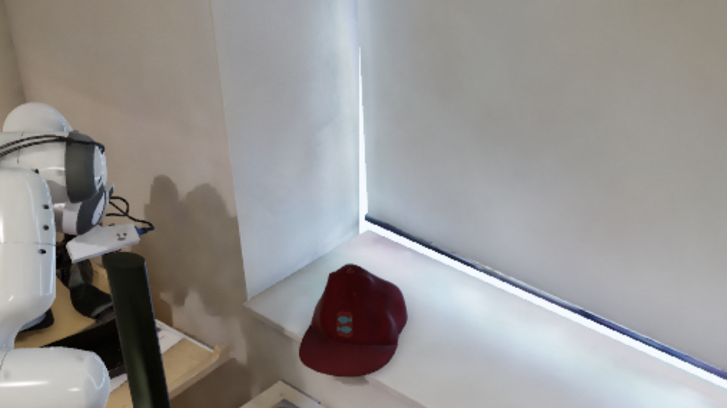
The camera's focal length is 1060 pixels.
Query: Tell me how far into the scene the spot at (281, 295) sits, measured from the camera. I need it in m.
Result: 2.27 m.
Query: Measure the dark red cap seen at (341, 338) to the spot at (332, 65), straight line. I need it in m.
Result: 0.58 m.
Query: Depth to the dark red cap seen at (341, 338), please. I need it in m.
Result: 2.07 m.
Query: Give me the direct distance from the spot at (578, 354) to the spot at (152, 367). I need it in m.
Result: 1.12 m.
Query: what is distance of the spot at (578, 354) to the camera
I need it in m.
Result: 2.04 m.
